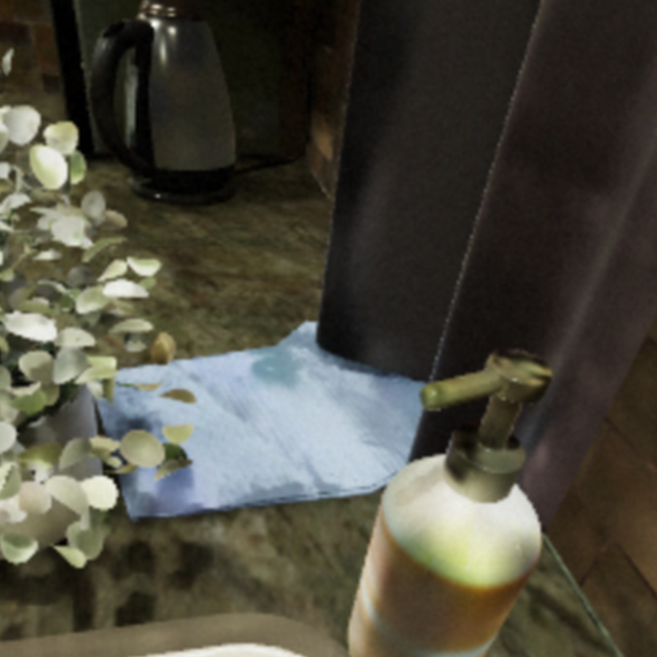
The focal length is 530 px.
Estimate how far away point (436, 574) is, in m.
0.188
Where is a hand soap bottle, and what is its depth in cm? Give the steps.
Position in the image: (458, 550)
Edge pixels: (378, 508), (540, 550)
Apparent size = √((540 - 378)² + (550 - 508)²) = 167 px
Actual size ≈ 6.0 cm
Depth = focal length × actual size / apparent size = 530 × 6.0 / 167 = 19.0 cm
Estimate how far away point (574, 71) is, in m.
0.207
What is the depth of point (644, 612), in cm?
26.2
